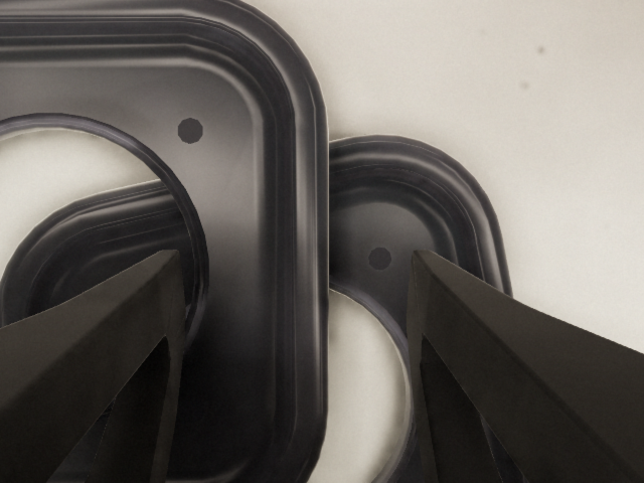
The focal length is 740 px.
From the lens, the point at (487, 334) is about 2.9 in away.
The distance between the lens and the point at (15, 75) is 4.6 in.
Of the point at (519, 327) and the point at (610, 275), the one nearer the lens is the point at (519, 327).
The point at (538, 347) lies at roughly 2.7 in from the camera.
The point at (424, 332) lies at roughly 4.0 in from the camera.
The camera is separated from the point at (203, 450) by 4.7 in.
